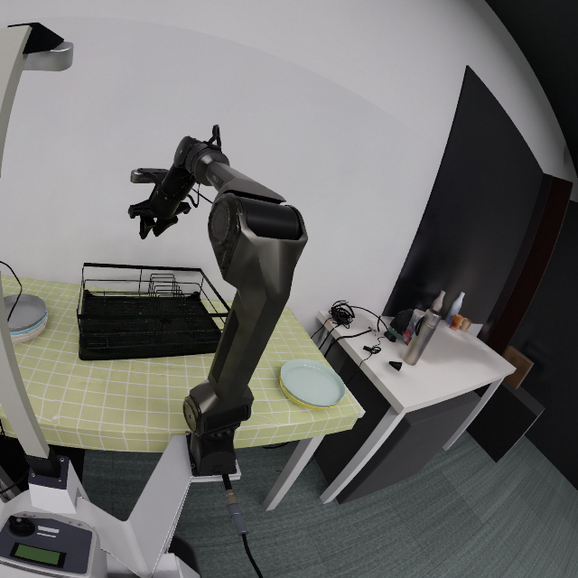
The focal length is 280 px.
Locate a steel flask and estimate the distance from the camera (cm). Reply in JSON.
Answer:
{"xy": [428, 321], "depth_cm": 95.5}

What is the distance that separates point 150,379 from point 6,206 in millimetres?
777

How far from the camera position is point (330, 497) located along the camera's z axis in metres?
1.040

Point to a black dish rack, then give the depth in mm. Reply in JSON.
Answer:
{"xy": [91, 317], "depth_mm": 510}

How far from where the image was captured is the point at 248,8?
1.920 ft

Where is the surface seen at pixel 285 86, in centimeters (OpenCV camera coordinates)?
(-1.0, -67.1, 76.9)

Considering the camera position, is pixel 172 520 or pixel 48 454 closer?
pixel 48 454

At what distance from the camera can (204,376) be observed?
2.149 ft

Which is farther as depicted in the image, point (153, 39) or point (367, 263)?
point (367, 263)

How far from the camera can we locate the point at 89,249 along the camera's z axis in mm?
769

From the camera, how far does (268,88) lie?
0.754m

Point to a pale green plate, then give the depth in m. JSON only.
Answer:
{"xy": [305, 381], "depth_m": 0.738}

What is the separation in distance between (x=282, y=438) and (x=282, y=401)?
94 mm

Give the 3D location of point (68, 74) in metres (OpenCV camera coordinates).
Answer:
(-0.665, -0.646, 0.485)

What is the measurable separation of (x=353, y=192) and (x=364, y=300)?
20.93 inches

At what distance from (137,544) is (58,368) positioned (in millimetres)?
413

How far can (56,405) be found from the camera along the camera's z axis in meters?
0.397

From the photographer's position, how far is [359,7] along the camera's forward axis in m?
0.674

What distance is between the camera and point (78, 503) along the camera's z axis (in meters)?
0.275

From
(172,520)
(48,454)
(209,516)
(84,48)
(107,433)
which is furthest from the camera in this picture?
(209,516)
